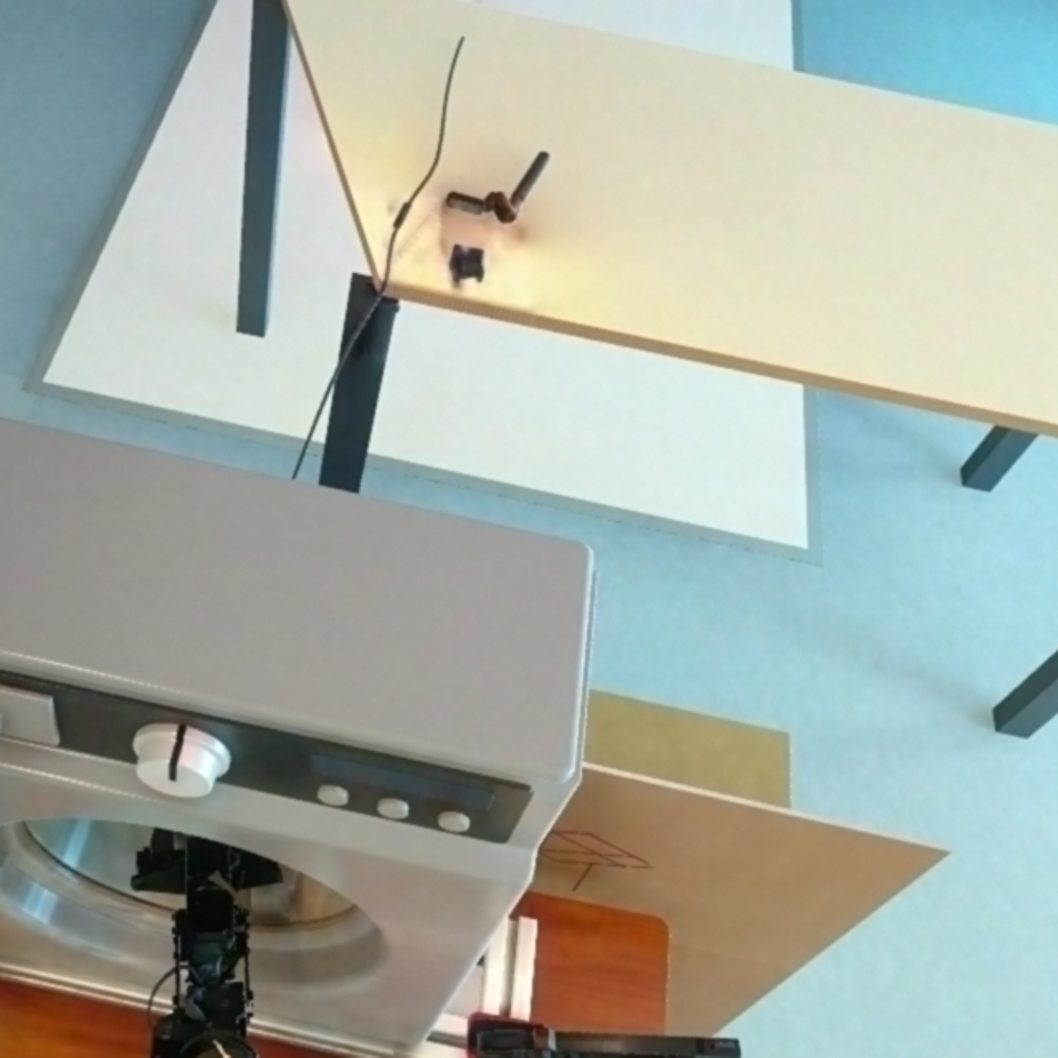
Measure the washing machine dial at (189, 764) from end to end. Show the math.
True size ≈ 4.9 cm
Opposite edges: (132, 745), (222, 775)
Apparent size = √((222 − 132)² + (775 − 745)²) = 95 px
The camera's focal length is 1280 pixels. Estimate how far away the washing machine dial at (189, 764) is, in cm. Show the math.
Distance from the camera = focal length × true size / apparent size = 1280 × 4.9 / 95 = 66.0 cm
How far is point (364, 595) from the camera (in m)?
0.65
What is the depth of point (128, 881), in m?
0.93
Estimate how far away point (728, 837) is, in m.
1.02
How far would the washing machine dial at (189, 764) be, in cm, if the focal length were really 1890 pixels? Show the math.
Distance from the camera = focal length × true size / apparent size = 1890 × 4.9 / 95 = 97.5 cm
